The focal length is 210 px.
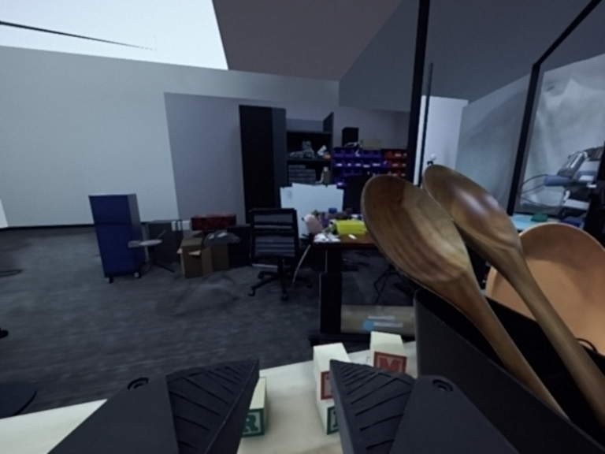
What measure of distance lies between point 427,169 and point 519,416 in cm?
16.9

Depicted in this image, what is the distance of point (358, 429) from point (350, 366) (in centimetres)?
5.1

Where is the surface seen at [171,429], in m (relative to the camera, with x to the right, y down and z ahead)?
(-0.039, 0.060, 0.061)

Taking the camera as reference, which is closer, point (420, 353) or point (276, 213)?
point (420, 353)

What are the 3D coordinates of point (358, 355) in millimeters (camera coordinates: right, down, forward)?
(72, 166, 267)

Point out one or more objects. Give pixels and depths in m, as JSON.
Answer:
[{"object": "wooden spoon", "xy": [399, 210], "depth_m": 0.142}]

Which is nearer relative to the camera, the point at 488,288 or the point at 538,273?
the point at 488,288

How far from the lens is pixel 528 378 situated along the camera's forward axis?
9.5cm

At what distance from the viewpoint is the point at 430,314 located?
144mm

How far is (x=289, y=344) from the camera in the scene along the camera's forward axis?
143.2 cm

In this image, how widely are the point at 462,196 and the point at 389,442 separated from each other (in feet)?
0.640

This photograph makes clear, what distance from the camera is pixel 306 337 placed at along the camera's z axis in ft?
4.891

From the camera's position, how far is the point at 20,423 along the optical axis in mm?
192

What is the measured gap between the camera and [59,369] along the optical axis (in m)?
1.244

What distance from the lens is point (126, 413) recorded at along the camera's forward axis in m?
0.066

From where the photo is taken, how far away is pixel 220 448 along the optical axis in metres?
0.067

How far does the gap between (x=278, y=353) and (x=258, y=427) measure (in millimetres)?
1345

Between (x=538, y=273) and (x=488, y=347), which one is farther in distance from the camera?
(x=538, y=273)
